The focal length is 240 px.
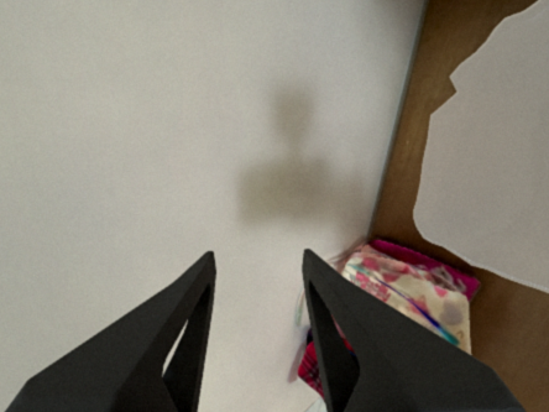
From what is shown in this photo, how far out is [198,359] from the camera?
84 millimetres

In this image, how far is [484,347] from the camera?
15.98 inches

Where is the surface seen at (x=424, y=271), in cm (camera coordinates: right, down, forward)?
(24.4, 11.3, 39.9)

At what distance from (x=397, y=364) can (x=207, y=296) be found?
77mm

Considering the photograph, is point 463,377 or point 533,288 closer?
point 463,377

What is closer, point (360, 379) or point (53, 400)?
point (53, 400)

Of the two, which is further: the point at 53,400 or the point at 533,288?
the point at 533,288

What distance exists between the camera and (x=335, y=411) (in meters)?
0.08

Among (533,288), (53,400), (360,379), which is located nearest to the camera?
(53,400)

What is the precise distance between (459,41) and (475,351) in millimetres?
503

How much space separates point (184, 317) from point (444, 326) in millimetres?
382

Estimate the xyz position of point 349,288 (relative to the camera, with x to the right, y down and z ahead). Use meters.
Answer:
(0.023, 0.027, 0.075)

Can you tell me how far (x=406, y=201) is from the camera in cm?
46.8

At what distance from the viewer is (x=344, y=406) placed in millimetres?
79

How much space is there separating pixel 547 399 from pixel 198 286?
0.57 m

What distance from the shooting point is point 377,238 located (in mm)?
519

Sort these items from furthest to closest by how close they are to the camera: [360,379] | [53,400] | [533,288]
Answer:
[533,288]
[360,379]
[53,400]

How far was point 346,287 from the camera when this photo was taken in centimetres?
7.6

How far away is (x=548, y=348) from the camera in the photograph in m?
0.35

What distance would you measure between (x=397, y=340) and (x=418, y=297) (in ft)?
1.17

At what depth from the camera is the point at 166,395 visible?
5.6 cm

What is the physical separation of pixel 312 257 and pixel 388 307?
1.55 inches

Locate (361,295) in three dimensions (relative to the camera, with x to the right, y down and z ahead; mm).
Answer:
(26, 28, 71)
